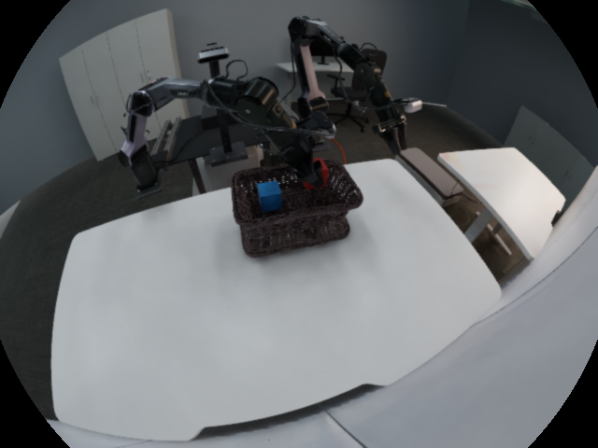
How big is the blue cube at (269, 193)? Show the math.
True span ≈ 6.9 cm
Opposite edges: (267, 182), (272, 210)
Apparent span = √((272 − 267)² + (210 − 182)²) = 28 px
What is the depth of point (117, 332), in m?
0.375
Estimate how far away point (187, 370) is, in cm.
35.2
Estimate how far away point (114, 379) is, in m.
0.296
